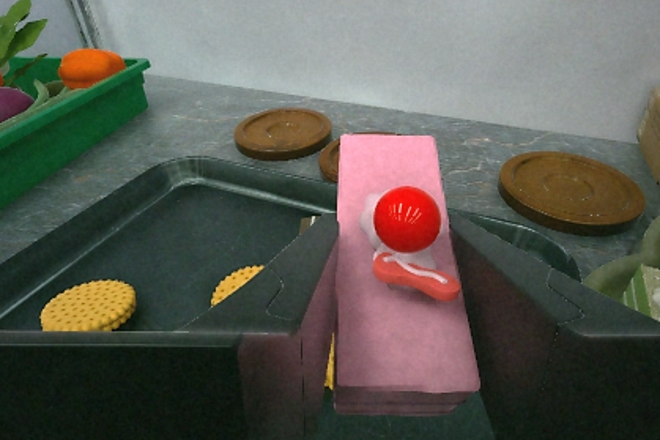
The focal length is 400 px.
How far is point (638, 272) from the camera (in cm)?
22.5
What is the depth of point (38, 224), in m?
0.34
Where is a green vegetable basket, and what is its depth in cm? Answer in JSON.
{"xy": [51, 136], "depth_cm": 39.4}
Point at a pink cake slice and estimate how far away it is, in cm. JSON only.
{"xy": [397, 180], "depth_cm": 10.4}
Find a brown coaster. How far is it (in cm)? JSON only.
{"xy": [604, 193], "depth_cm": 33.0}
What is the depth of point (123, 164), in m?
0.42
